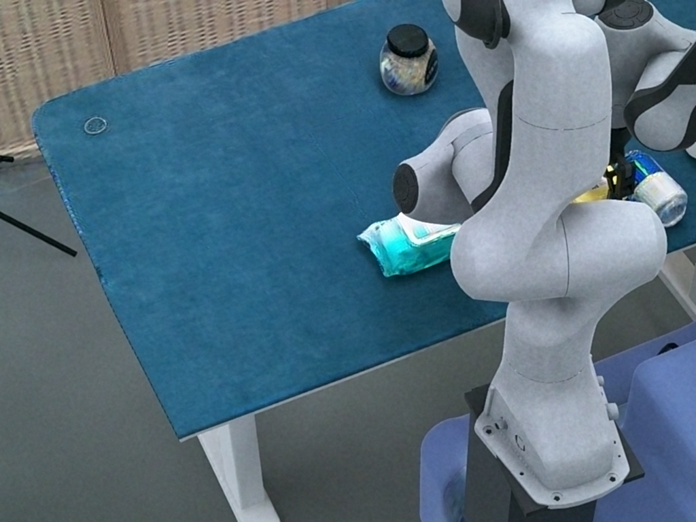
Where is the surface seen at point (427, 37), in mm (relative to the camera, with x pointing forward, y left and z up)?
(2451, -127, 358)

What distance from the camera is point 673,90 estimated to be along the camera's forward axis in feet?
6.304

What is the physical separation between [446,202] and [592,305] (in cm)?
31.9

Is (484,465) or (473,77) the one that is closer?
(473,77)

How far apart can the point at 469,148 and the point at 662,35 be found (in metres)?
0.289

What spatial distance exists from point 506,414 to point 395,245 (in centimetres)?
35.0

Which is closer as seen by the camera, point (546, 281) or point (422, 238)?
point (546, 281)

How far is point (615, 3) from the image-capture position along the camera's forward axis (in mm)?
1715

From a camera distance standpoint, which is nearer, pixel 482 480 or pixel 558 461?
pixel 558 461

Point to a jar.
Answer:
(420,77)

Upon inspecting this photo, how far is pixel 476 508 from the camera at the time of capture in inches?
89.78

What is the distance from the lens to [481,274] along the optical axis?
5.835 ft

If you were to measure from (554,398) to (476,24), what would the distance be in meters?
0.531

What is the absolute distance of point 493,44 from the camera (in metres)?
1.691

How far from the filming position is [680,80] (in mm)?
1910

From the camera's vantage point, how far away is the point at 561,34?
1.642 metres

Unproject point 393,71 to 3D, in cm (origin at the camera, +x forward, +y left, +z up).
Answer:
(245.3, -7.2, 30.3)

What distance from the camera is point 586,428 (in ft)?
6.440
